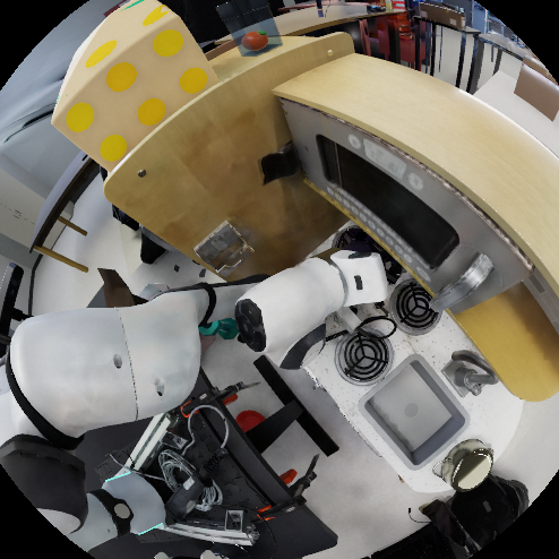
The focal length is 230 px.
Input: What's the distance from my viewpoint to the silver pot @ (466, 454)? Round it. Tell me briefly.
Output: Close to 28 cm.
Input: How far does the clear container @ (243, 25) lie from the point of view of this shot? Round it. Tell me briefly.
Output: 18 cm.
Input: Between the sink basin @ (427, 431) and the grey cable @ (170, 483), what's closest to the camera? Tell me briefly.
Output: The grey cable, it seems.
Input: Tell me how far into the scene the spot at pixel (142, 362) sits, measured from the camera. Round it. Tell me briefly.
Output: The spot at pixel (142, 362) sits about 15 cm away.
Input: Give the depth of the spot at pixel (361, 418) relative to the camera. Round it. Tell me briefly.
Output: The spot at pixel (361, 418) sits about 43 cm away.
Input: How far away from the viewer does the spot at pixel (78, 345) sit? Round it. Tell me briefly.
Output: The spot at pixel (78, 345) sits about 12 cm away.
